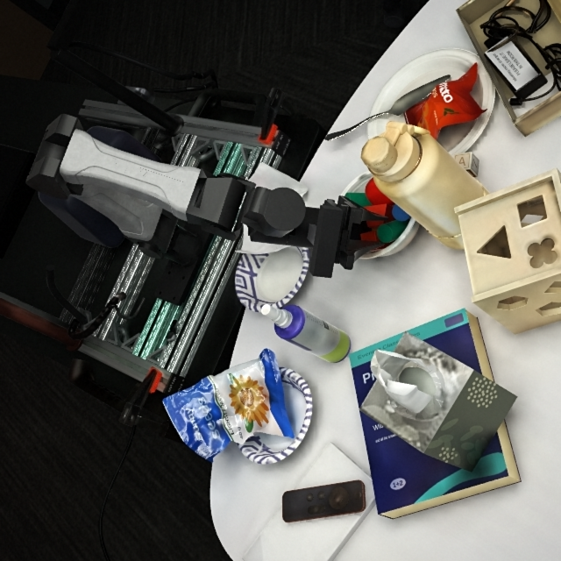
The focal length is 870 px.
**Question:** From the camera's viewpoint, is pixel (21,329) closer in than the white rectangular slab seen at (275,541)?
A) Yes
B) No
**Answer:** B

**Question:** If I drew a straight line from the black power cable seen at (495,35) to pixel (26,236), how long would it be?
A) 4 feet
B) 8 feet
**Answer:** A

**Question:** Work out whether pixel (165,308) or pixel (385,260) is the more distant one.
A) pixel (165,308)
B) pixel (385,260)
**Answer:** A

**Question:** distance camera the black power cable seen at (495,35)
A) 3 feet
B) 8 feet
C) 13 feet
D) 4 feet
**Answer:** D

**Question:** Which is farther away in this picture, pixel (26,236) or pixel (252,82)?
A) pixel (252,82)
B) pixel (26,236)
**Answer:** A

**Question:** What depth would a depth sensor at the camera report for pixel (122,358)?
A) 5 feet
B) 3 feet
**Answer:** A

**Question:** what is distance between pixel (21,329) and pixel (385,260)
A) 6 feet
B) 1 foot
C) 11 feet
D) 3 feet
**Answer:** D

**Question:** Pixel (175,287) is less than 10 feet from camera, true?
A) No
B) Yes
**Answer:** B

